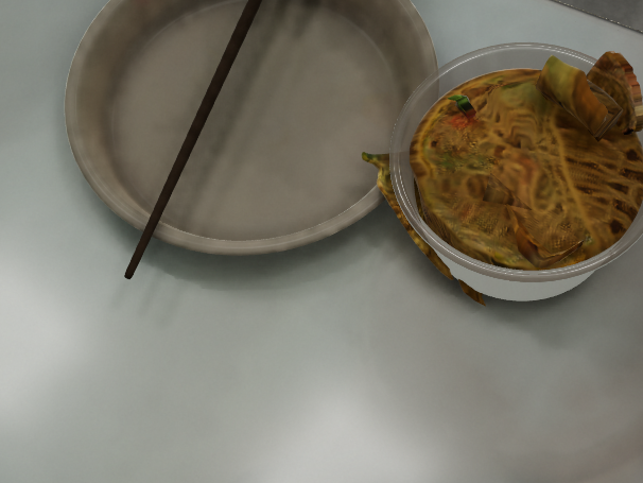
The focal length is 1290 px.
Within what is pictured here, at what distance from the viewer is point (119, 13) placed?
693mm

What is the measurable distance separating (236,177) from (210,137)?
29 millimetres

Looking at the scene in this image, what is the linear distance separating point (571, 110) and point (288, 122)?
16.5 cm

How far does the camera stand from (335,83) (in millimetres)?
693

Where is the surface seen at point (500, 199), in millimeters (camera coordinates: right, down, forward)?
(81, -19, 586)

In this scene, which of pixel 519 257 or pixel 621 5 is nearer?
pixel 519 257

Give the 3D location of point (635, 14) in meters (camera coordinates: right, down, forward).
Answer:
(0.295, -0.214, 1.227)

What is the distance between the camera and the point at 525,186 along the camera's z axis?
23.23 inches

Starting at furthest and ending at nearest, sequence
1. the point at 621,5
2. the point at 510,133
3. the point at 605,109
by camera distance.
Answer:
the point at 621,5 → the point at 510,133 → the point at 605,109

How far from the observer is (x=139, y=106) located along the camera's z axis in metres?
0.695

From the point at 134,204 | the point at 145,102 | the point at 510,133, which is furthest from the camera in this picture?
the point at 145,102

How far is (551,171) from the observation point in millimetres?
592

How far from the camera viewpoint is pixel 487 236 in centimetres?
58.7

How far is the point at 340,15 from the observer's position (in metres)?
0.712

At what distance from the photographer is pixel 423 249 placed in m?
0.619

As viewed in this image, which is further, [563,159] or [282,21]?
[282,21]

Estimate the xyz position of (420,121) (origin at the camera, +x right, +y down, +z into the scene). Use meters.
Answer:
(0.047, -0.057, 0.620)

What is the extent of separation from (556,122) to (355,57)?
0.454 feet

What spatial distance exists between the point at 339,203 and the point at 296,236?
4.7 cm

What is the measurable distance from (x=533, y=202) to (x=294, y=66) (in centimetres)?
17.5

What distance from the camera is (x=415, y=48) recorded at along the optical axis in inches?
26.41

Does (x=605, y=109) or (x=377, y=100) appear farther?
(x=377, y=100)

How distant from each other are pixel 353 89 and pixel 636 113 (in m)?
0.161
